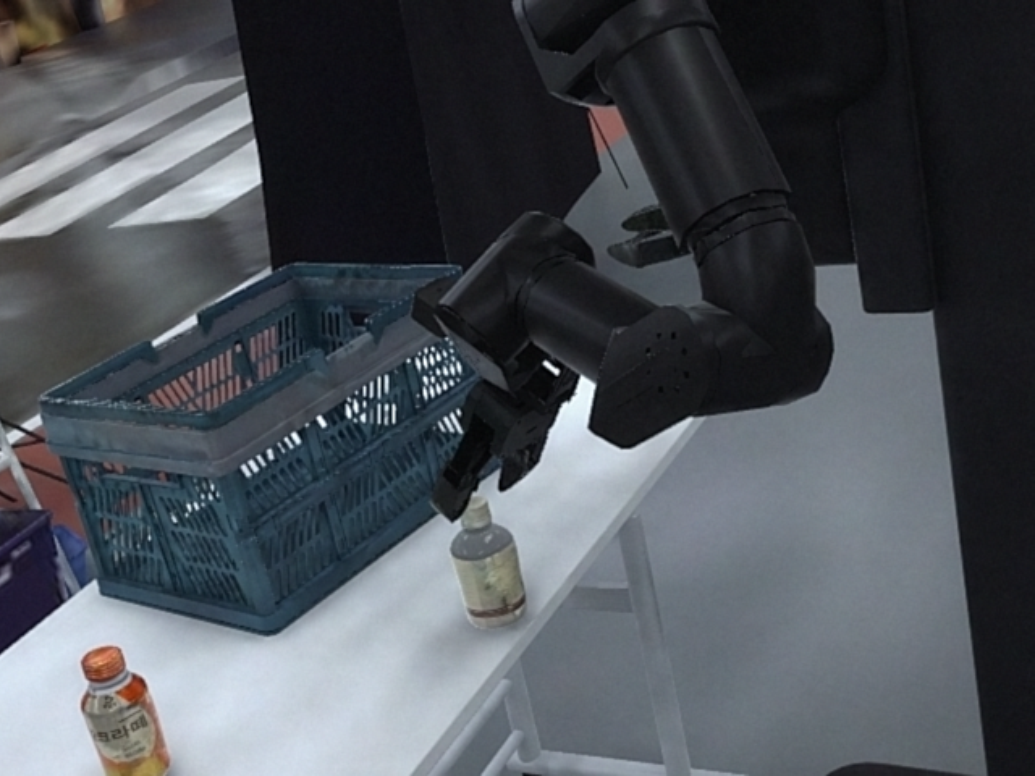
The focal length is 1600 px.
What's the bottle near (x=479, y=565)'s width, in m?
0.06 meters

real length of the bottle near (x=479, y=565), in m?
0.11 meters

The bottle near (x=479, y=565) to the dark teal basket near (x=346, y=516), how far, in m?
0.25 meters

